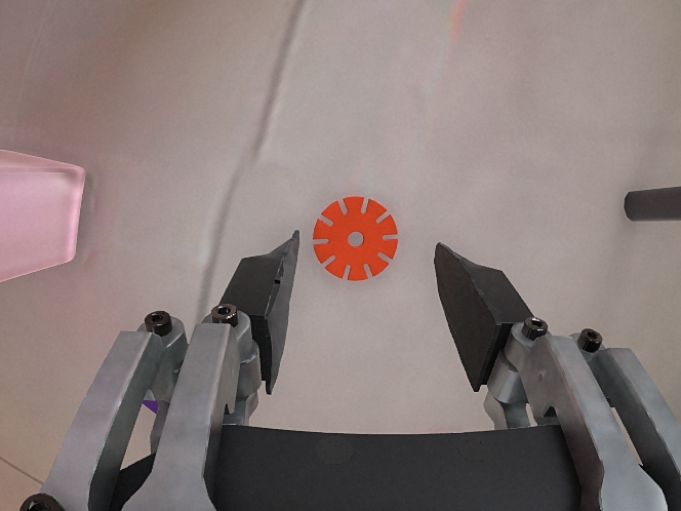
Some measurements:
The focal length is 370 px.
How much distance lies between the surface at x=264, y=351 and the stool at pixel x=662, y=205, point to point (millimeters)?
Answer: 172
How far from the camera would you say the orange notched disc at pixel x=332, y=232 is (millimeters)?
Answer: 143
Which one is closer up, the surface at x=527, y=357 or the stool at pixel x=662, y=205?
Answer: surface at x=527, y=357
Give me the range from the camera to the surface at x=447, y=448. (in millimeters)
Answer: 45
Check whether the distance from the camera to the surface at x=264, y=351 exceeds 36 millimeters.
Answer: Yes
How far from the camera would you say the surface at x=244, y=370 is (millimeters)?
Answer: 70
How far does the surface at x=559, y=387 lie from the point of view of this shot (millimeters)?
Answer: 50
Please compute the straight-line distance between the orange notched disc at pixel x=332, y=232 and the surface at x=527, y=357. (in millimeters)
Answer: 92
